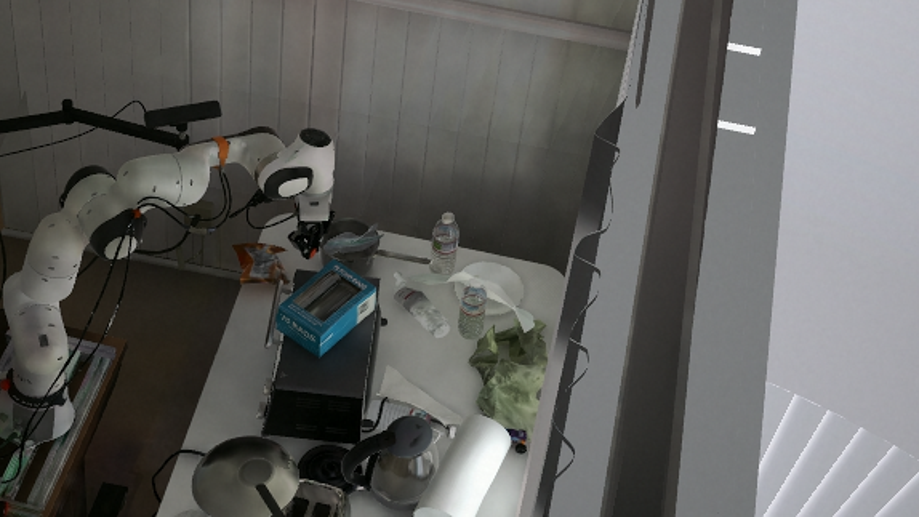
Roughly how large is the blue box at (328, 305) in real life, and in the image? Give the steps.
Actual size ≈ 21.3 cm
Endpoints: (291, 338), (361, 277)
Apparent size = √((361 − 291)² + (338 − 277)²) = 93 px
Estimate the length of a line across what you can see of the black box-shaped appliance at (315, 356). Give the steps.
Actual size ≈ 22.9 cm
Endpoints: (277, 352), (375, 363)
Apparent size = √((375 − 277)² + (363 − 352)²) = 99 px
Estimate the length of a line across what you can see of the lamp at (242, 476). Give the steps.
Actual size ≈ 19.7 cm
Endpoints: (192, 476), (298, 476)
Apparent size = 298 − 192 = 106 px
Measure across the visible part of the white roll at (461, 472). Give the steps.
Actual size ≈ 12.5 cm
Endpoints: (440, 461), (489, 487)
Apparent size = √((489 − 440)² + (487 − 461)²) = 55 px
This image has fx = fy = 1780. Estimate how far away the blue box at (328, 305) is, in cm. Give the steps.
Depth = focal length × actual size ÷ apparent size = 1780 × 21.3 ÷ 93 = 407.7 cm
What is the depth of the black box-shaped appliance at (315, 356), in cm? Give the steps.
Depth = focal length × actual size ÷ apparent size = 1780 × 22.9 ÷ 99 = 411.7 cm
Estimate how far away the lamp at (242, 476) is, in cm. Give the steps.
Depth = focal length × actual size ÷ apparent size = 1780 × 19.7 ÷ 106 = 330.8 cm
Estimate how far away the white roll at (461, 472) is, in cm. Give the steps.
Depth = focal length × actual size ÷ apparent size = 1780 × 12.5 ÷ 55 = 404.5 cm
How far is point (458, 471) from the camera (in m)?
3.923
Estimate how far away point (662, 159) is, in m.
2.403
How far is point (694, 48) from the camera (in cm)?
257.2
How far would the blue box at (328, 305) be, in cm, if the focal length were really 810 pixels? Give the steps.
Depth = focal length × actual size ÷ apparent size = 810 × 21.3 ÷ 93 = 185.5 cm
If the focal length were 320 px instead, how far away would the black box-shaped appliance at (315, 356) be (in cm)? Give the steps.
Depth = focal length × actual size ÷ apparent size = 320 × 22.9 ÷ 99 = 74.0 cm
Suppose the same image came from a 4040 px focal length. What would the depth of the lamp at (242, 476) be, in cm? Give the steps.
Depth = focal length × actual size ÷ apparent size = 4040 × 19.7 ÷ 106 = 750.8 cm
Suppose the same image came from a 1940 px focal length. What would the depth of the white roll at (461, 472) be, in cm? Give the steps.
Depth = focal length × actual size ÷ apparent size = 1940 × 12.5 ÷ 55 = 440.9 cm
